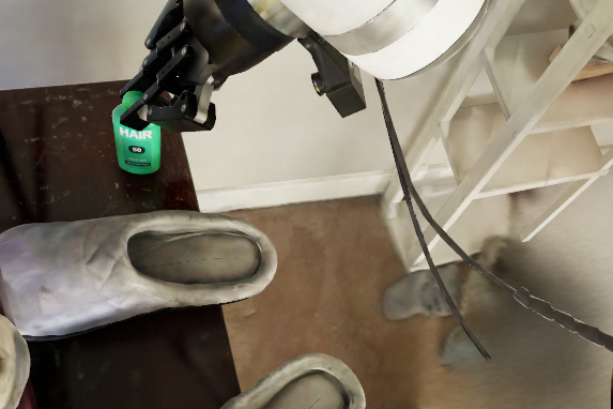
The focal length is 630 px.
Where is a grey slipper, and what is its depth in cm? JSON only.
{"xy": [55, 283], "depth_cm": 49.2}
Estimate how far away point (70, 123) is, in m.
0.63
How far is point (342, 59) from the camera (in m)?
0.48
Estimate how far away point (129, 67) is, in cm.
100.8
